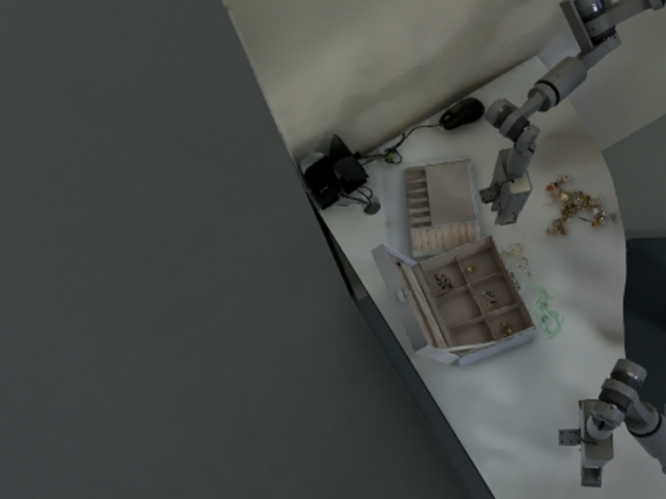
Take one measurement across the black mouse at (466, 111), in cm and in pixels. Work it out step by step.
Actual span ~ 11.0 cm
Endpoints: (439, 121), (484, 105)
Apparent span = sqrt((484 - 439)**2 + (121 - 105)**2) = 48 px
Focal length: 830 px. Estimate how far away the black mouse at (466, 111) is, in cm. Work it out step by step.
Depth = focal length * actual span / apparent span = 830 * 11.0 / 48 = 190.2 cm
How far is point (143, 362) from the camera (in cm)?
267.1
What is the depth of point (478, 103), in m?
1.94
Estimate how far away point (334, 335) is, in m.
2.60
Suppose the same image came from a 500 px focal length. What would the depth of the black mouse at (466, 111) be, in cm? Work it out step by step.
Depth = focal length * actual span / apparent span = 500 * 11.0 / 48 = 114.6 cm
